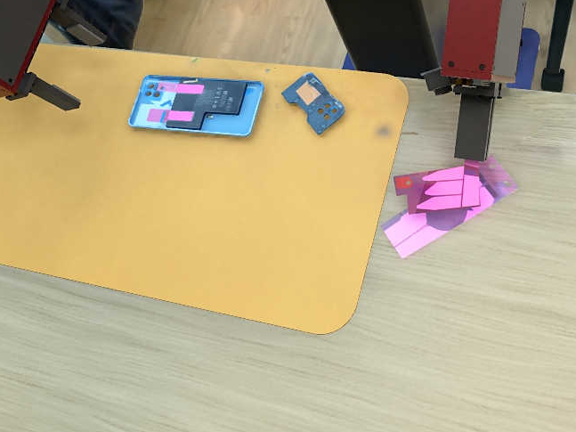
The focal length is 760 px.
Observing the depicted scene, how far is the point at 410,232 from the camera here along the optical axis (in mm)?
763

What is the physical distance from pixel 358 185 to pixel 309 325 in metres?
0.155

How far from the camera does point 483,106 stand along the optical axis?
0.699 m

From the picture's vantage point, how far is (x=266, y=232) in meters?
0.816

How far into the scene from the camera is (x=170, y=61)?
947 mm

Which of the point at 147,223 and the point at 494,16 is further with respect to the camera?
the point at 147,223

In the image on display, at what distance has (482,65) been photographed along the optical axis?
2.078 ft

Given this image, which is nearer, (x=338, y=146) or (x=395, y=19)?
(x=338, y=146)

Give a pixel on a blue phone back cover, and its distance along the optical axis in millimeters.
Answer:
(225, 126), 878 millimeters

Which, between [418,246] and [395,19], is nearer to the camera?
[418,246]

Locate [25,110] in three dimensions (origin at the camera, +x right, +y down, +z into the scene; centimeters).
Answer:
(-33.9, -13.7, 99.2)

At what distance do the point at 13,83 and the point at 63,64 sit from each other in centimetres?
21.2

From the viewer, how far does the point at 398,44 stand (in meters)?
1.270

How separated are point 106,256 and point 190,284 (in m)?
0.114

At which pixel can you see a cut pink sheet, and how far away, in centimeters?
(441, 195), 74.0 centimeters

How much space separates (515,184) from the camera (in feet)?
2.451

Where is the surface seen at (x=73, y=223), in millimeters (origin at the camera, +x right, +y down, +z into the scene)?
(-249, 8, 900)

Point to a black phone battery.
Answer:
(195, 101)

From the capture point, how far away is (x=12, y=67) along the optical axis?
79.8 centimetres

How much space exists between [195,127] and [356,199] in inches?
8.55
